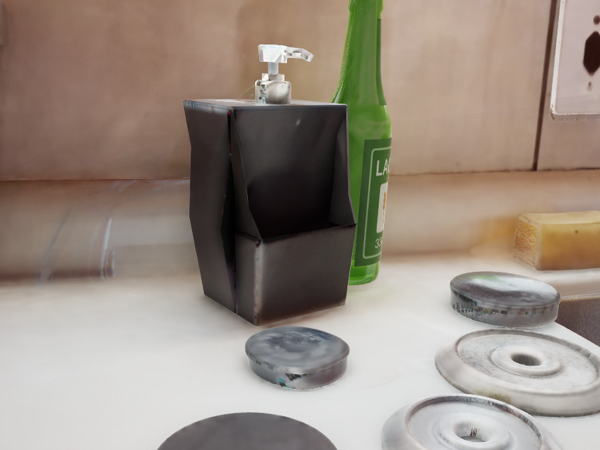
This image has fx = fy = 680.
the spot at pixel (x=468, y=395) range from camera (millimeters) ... 367
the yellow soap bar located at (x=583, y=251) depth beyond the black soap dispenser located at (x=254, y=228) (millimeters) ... 162
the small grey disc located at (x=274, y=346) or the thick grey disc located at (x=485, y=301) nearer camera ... small grey disc
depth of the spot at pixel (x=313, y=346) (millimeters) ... 412
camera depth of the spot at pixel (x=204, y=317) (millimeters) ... 491
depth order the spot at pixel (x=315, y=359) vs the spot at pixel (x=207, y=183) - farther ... spot at pixel (x=207, y=183)
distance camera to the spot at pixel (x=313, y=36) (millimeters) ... 605
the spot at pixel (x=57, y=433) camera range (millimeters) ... 339
